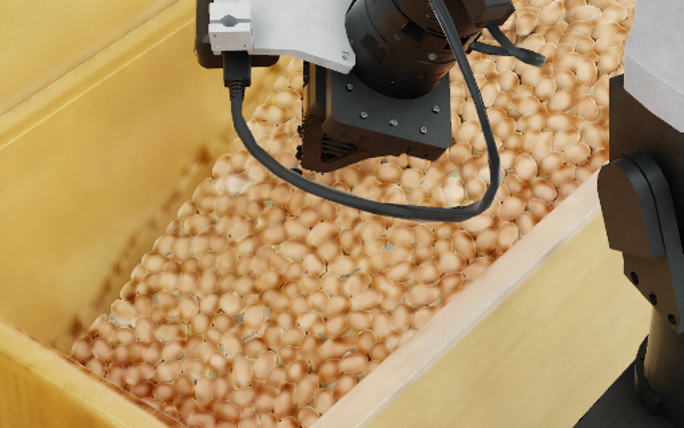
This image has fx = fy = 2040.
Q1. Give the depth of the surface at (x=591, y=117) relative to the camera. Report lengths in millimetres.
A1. Roughly 1084 mm.

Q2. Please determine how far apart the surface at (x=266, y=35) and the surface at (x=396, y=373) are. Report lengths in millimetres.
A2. Roughly 199 mm.

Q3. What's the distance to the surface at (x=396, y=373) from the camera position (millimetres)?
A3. Roughly 878 mm.

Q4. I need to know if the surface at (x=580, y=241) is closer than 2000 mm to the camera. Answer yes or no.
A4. Yes.

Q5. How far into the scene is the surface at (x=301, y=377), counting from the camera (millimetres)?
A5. Roughly 1068 mm.

